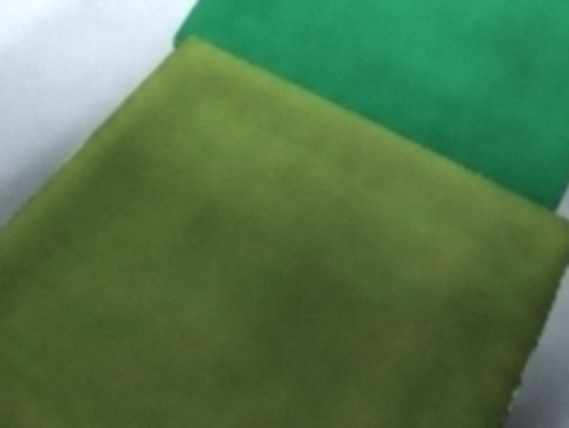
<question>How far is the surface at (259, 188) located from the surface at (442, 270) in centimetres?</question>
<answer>2.2 cm</answer>
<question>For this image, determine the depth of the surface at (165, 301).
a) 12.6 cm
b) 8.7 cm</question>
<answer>b)</answer>
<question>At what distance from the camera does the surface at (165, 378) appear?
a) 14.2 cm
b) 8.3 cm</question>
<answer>b)</answer>
